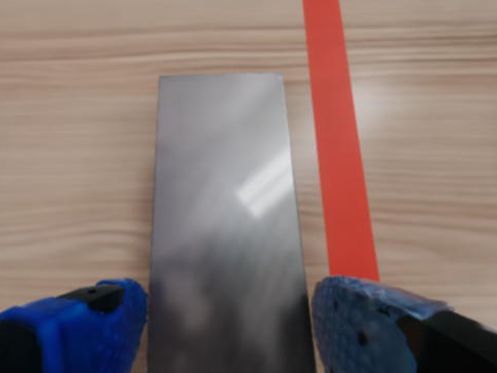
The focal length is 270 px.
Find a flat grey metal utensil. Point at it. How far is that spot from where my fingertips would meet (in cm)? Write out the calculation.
Where the fingertips would meet: pixel (228, 285), depth ≈ 7.6 cm
Flat grey metal utensil: pixel (225, 299), depth ≈ 7.3 cm
Ahead = object depth - fingertip depth = 7.3 - 7.6 = -0.3 cm
Right of the fingertips ≈ -0.1 cm
Down from the fingertips ≈ 0.3 cm
Distance = √(ahead² + right² + down²) = √((-0.3)² + (-0.1)² + 0.3²) = 0.4 cm
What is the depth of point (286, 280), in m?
0.075
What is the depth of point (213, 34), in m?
0.146
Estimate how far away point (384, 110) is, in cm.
13.2
